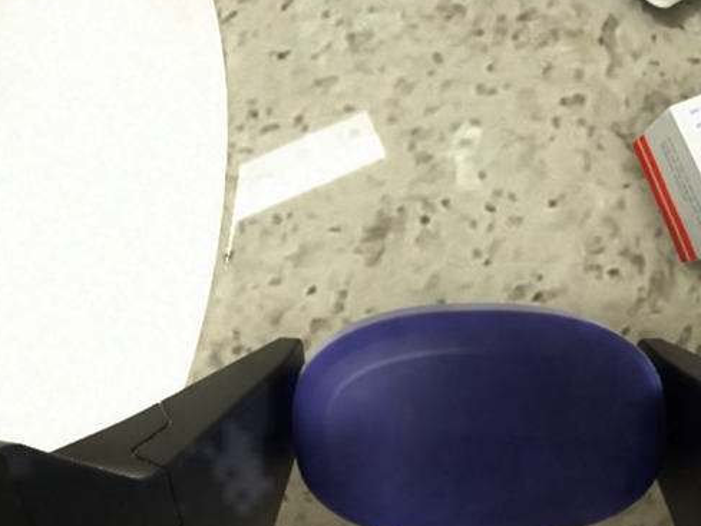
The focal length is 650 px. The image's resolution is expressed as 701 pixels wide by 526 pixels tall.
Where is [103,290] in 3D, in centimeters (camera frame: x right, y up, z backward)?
(-11.7, -1.3, -29.2)

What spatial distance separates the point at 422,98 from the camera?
15.9 centimetres

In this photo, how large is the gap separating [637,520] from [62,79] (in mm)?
333

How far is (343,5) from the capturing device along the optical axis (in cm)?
16.2

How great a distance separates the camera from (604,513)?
0.082 meters

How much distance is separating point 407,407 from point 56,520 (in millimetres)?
51

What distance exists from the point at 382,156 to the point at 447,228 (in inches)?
0.96

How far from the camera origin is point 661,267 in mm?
150

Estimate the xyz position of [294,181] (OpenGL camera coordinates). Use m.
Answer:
(-0.014, 0.021, -0.162)

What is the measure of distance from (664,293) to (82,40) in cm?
30.5

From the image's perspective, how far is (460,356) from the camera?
0.275 ft

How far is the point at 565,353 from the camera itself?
83mm

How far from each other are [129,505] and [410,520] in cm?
4.4

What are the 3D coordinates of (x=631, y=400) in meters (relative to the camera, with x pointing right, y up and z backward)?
(0.039, -0.019, -0.082)

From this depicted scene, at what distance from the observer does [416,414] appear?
84 mm

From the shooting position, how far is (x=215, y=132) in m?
0.249

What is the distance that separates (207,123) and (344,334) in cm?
18.8

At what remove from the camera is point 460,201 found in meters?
0.157
